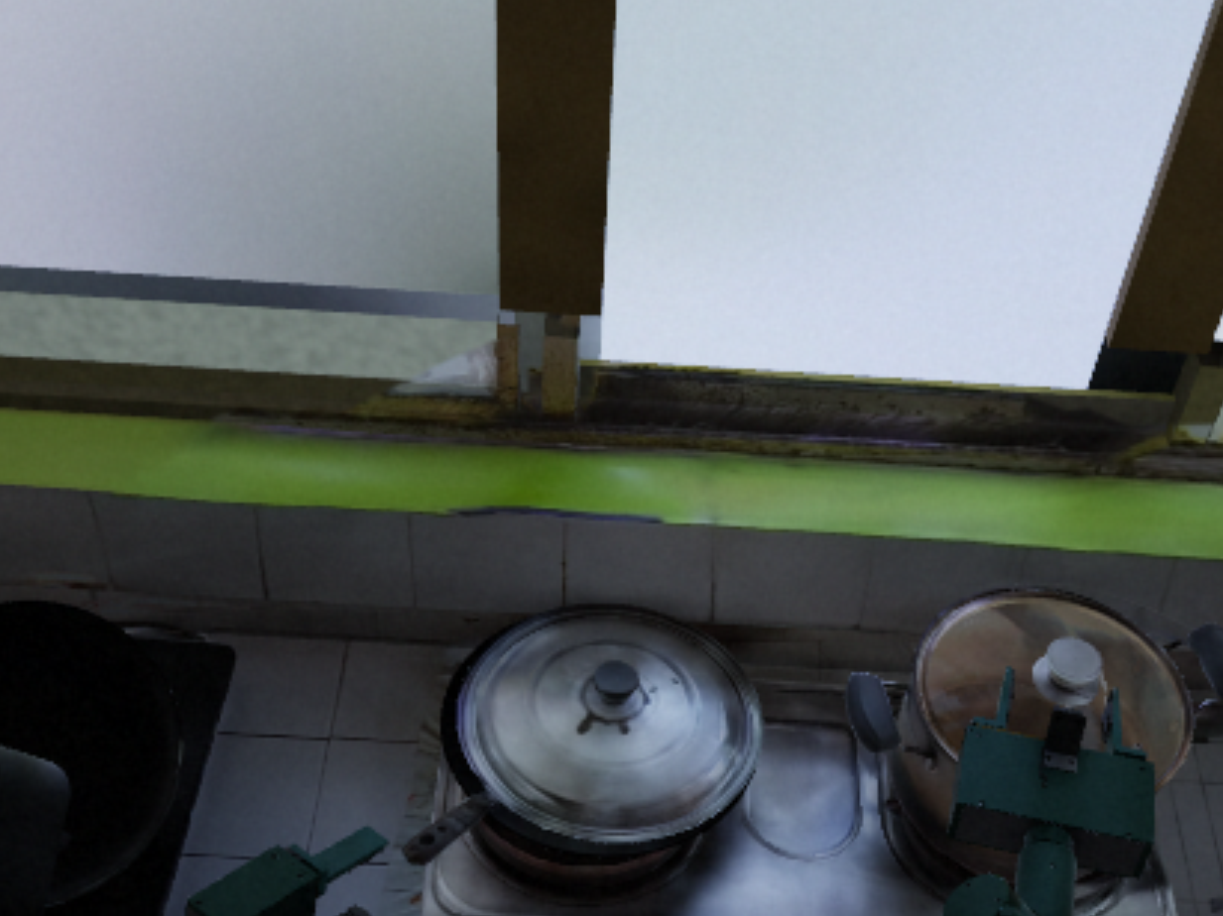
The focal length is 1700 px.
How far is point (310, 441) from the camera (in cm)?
165.5
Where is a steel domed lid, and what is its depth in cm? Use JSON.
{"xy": [578, 733], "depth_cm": 156.7}
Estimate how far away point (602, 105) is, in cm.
143.4
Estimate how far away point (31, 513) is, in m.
1.63
